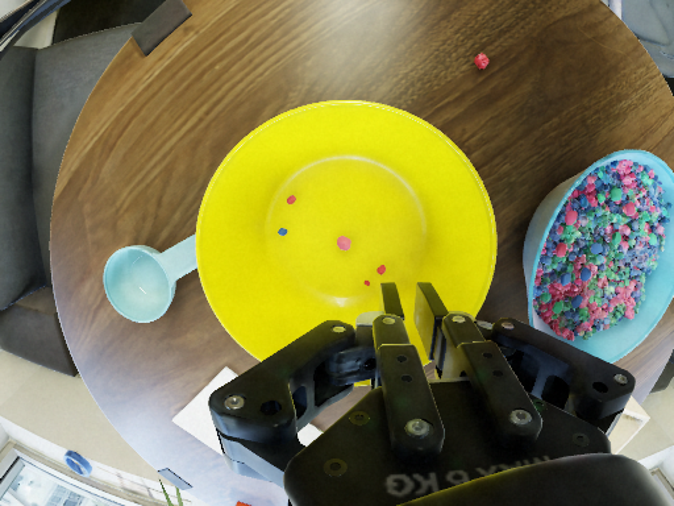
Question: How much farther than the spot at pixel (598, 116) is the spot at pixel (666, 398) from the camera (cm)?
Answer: 76.3 centimetres behind.

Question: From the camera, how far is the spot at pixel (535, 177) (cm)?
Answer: The spot at pixel (535, 177) sits about 23.4 centimetres away.

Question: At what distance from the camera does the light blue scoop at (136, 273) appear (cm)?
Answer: 25.9 centimetres from the camera.

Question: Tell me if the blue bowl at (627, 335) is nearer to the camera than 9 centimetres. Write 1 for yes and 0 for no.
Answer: 0

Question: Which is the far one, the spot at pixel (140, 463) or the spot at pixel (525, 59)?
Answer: The spot at pixel (140, 463) is the farther one.

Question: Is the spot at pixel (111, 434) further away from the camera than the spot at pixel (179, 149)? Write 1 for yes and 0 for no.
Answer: 1

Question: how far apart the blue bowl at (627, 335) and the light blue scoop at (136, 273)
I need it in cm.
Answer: About 43.1 centimetres apart.

